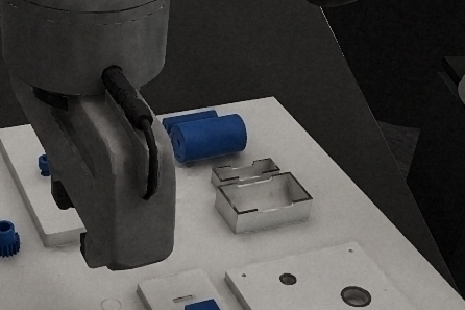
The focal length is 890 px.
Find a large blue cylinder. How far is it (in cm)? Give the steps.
Pixel: (194, 145)
Edge pixels: (205, 119), (212, 157)
Span in the image = √((212 - 205)² + (157 - 119)²) = 39 px
Physical span ≈ 3.3 cm
Depth = focal length × physical span / span in the image = 890 × 3.3 / 39 = 75.3 cm
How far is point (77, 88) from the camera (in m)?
0.452
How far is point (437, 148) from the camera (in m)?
0.940
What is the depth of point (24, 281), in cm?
64.3
